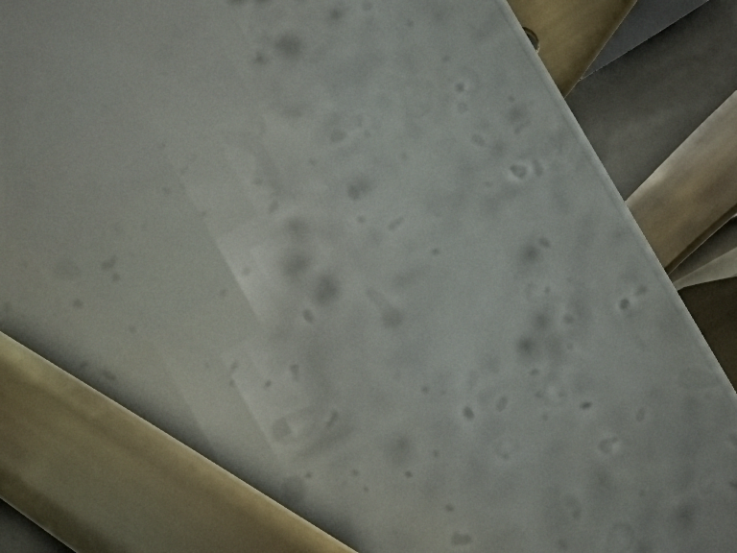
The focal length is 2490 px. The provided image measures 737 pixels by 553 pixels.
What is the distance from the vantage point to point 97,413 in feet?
1.215

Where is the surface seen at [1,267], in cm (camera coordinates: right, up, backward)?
(-5.7, 0.1, -38.4)

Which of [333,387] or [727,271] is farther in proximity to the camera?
[727,271]

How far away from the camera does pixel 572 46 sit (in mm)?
450

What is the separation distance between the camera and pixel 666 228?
1.636 feet

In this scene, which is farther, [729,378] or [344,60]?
[729,378]

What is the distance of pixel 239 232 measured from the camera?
38.6 cm

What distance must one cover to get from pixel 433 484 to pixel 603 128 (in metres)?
0.185

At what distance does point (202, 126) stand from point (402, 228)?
0.115 ft

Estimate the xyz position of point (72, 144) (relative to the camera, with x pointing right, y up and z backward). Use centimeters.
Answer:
(-4.6, 2.1, -38.7)

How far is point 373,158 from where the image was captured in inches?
15.28

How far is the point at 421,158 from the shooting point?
0.388m

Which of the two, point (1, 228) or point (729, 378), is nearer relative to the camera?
point (1, 228)

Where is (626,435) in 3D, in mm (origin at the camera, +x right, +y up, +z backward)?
(40, -24, -383)

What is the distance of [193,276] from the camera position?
0.385 meters

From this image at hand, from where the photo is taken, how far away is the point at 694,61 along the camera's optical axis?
552 mm

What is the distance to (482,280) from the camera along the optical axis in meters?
0.386

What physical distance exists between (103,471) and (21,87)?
6.3cm

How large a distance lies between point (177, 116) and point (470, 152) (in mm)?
46

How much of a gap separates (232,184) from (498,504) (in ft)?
0.211
